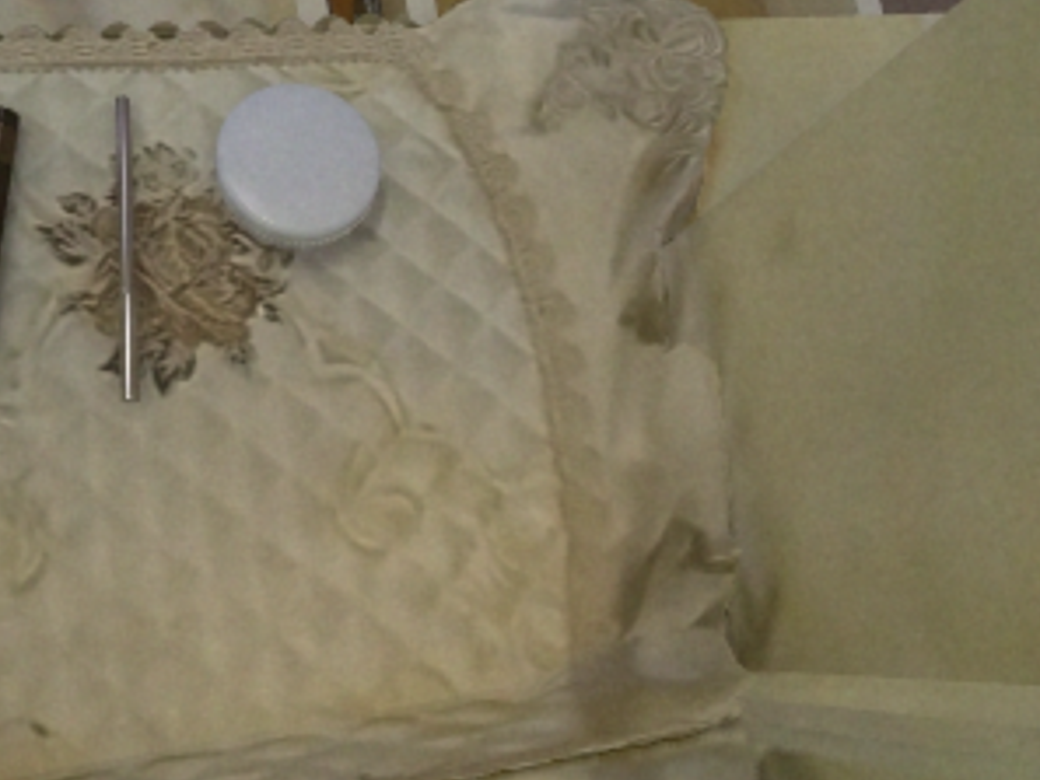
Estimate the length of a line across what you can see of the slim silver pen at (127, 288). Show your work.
Actual size ~ 15.0 cm
Endpoints: (124, 95), (130, 402)
Apparent size = sqrt((130 - 124)**2 + (402 - 95)**2) = 307 px
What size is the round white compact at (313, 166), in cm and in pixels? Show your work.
Actual size ~ 7.7 cm
Endpoints: (214, 166), (381, 166)
Apparent size = 381 - 214 = 167 px
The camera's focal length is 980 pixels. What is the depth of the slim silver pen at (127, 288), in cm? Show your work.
Depth = focal length * actual size / apparent size = 980 * 15.0 / 307 = 47.9 cm
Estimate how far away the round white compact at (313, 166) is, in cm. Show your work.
Depth = focal length * actual size / apparent size = 980 * 7.7 / 167 = 45.2 cm
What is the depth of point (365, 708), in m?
0.435
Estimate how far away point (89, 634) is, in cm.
42.0
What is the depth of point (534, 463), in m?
0.474
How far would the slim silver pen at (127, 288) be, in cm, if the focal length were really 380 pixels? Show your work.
Depth = focal length * actual size / apparent size = 380 * 15.0 / 307 = 18.6 cm
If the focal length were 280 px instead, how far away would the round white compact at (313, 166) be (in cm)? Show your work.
Depth = focal length * actual size / apparent size = 280 * 7.7 / 167 = 12.9 cm
